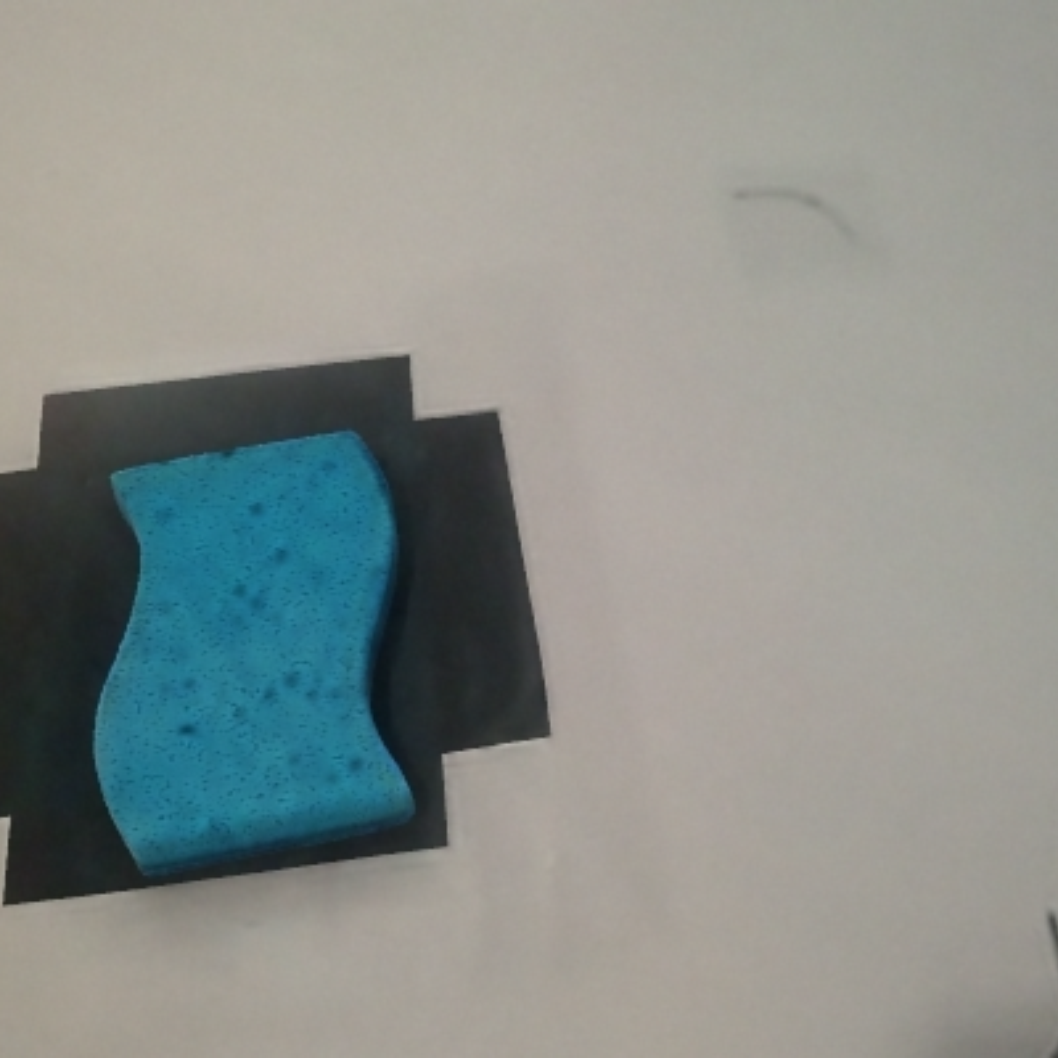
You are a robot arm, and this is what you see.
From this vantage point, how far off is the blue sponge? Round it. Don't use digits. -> forty-two centimetres
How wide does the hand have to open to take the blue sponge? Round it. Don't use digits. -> six centimetres
